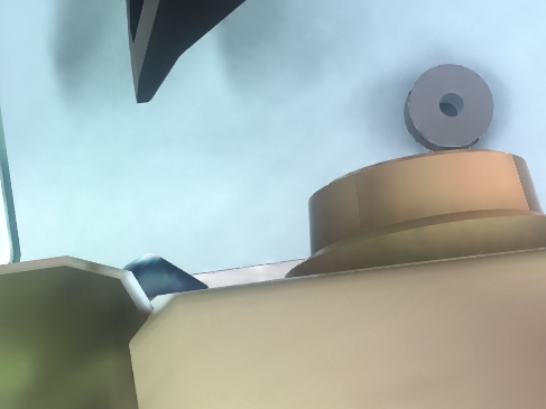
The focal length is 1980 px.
**Question:** For this image, determine the depth of the bobbin at <475, 108>.
A: 70.4 centimeters
B: 154.7 centimeters
C: 47.5 centimeters
D: 104.4 centimeters
**Answer:** C

**Question:** For this image, determine the depth of pixel <17, 238>.
A: 273.3 centimeters
B: 46.5 centimeters
C: 151.5 centimeters
D: 84.0 centimeters
**Answer:** B

**Question:** For this image, determine the depth of pixel <436, 61>.
A: 48.7 centimeters
B: 32.6 centimeters
**Answer:** A

**Question:** For this image, determine the depth of pixel <285, 393>.
A: 15.2 centimeters
B: 22.2 centimeters
**Answer:** B

**Question:** For this image, determine the depth of pixel <472, 406>.
A: 11.8 centimeters
B: 22.3 centimeters
C: 6.2 centimeters
D: 42.1 centimeters
**Answer:** B

**Question:** For this image, determine the depth of pixel <1, 17>.
A: 47.9 centimeters
B: 102.1 centimeters
C: 69.9 centimeters
**Answer:** A

**Question:** Pixel <438, 172> or pixel <20, 253>, farther from camera?
A: pixel <438, 172>
B: pixel <20, 253>
**Answer:** B

**Question:** For the log: distance between the bobbin at <475, 108> and pixel <436, 61>?
**Answer:** 1.9 centimeters

